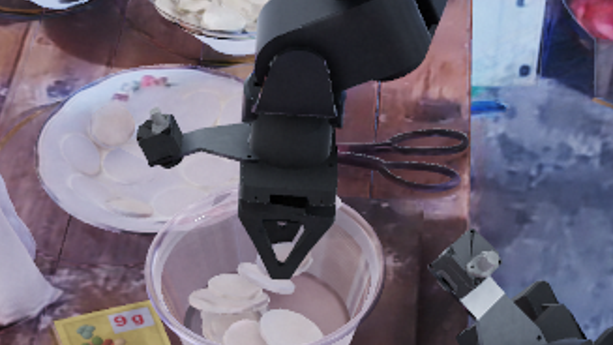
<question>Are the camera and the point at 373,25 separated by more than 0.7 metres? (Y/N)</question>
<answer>Y.</answer>
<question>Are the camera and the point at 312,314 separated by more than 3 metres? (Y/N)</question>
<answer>N.</answer>
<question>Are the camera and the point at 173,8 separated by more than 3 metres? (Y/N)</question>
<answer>N.</answer>
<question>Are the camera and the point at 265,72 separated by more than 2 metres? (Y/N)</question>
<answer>N.</answer>
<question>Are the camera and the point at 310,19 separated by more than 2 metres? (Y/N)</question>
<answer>N.</answer>
